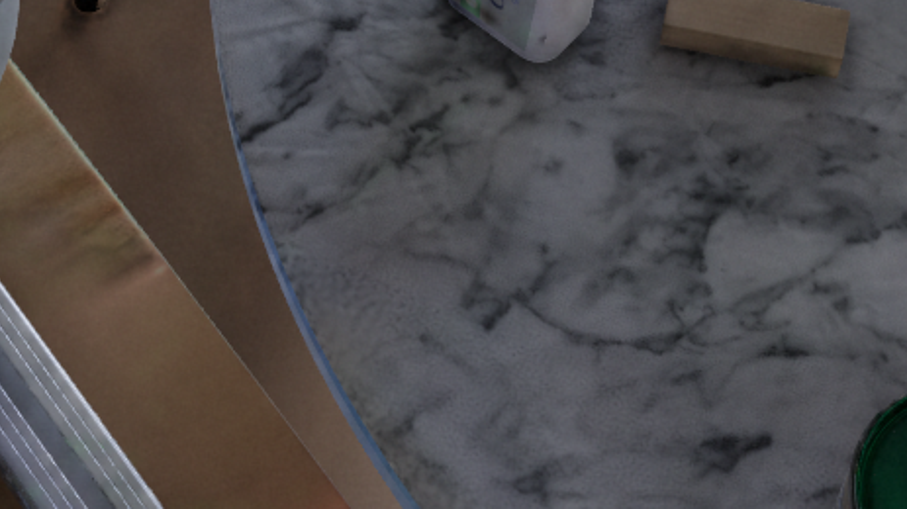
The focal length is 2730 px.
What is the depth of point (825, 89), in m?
1.125
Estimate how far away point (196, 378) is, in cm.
107.4
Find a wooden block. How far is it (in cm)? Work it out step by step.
Position in the image: (796, 26)
Opposite edges: (666, 10), (844, 44)
Span in pixels = sqrt((844 - 666)^2 + (44 - 10)^2) = 181 px
Actual span: about 7.4 cm
Distance = focal length * actual span / span in pixels = 2730 * 7.4 / 181 = 111.6 cm
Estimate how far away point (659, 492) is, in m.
1.032
